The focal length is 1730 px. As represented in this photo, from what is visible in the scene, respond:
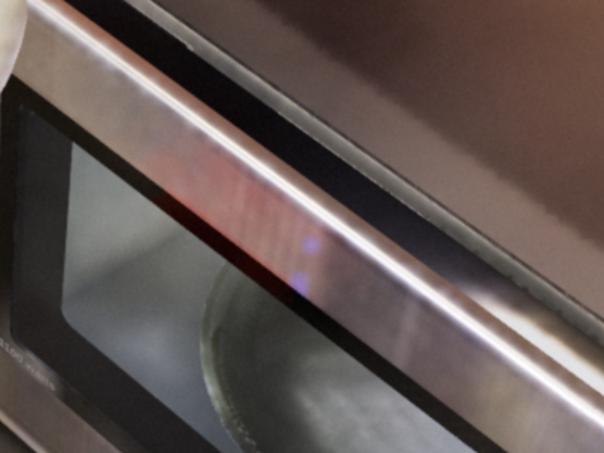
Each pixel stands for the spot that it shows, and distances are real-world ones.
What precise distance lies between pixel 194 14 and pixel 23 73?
0.254ft

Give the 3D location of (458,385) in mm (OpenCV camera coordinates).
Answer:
(54, 55, 597)

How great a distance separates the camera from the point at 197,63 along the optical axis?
66.2 cm

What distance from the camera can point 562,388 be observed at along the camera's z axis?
56.3 centimetres

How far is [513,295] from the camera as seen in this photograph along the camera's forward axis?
1.941ft

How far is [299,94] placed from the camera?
0.65 metres

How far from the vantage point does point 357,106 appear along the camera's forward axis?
648 mm

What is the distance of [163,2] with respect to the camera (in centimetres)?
67.9

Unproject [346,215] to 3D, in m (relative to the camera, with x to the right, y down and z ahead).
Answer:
(0.016, -0.004, 0.609)

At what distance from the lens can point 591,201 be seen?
62.7 centimetres

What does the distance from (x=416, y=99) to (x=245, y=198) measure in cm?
7.8

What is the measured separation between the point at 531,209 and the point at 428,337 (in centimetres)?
6.3

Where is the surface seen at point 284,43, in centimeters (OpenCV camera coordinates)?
(-0.7, -7.1, 67.0)

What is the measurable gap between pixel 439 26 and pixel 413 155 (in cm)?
8.4

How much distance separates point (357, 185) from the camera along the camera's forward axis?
0.62 meters

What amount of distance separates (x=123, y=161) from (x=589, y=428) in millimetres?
222

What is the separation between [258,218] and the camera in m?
0.64
